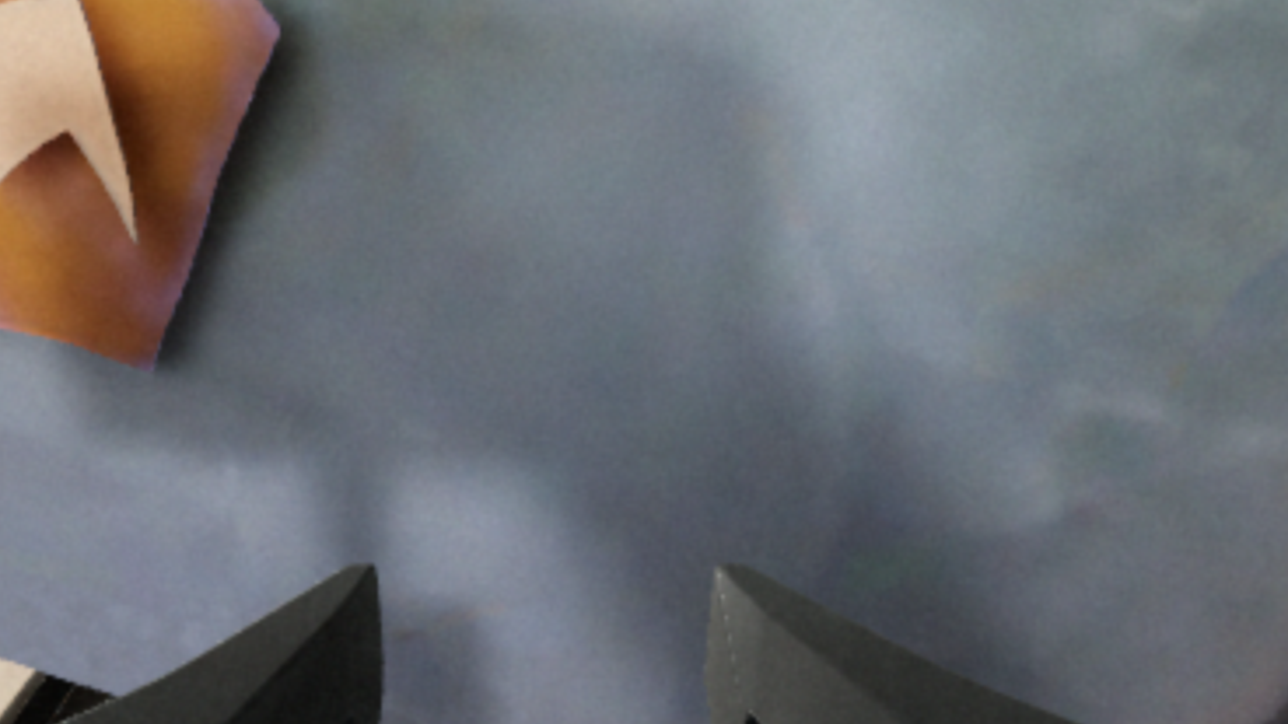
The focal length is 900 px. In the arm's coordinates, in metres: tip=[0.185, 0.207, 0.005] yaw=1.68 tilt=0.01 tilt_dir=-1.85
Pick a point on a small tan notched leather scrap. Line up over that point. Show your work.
Small tan notched leather scrap: pixel (50, 64)
Where the gripper would land: (536, 340)
Offset right in the image ~ -0.079 m
Offset up in the image ~ 0.048 m
Image right, in the arm's axes = (cos(yaw), sin(yaw)) = (cos(1.68), sin(1.68)) = (-0.109, 0.994)
Image up, in the arm's axes = (-sin(yaw), cos(yaw)) = (-0.994, -0.109)
Move = offset right * image right + offset up * image up = -0.079 * (-0.109, 0.994) + 0.048 * (-0.994, -0.109) = (-0.039, -0.084) m
New position = tip + move = (0.185, 0.207) + (-0.039, -0.084) = (0.146, 0.123) m
Length of the move = sqrt((-0.039)**2 + (-0.084)**2) = 0.093 m
Lined up already (within 0.02 m)? 0.093 >= 0.02, so no
